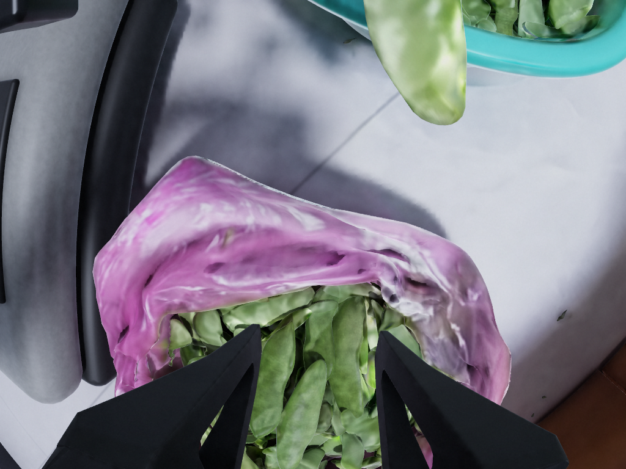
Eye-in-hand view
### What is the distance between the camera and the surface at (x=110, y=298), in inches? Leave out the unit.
9.3

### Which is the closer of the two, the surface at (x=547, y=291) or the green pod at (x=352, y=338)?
green pod at (x=352, y=338)

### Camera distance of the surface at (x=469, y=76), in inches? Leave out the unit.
11.9

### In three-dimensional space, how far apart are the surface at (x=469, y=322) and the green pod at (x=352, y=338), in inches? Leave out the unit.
4.2

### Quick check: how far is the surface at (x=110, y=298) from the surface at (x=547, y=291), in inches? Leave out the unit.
18.7

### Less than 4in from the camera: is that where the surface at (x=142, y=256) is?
no

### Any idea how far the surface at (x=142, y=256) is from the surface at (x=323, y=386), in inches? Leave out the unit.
7.8

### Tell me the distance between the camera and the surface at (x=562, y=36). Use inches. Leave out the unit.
6.8

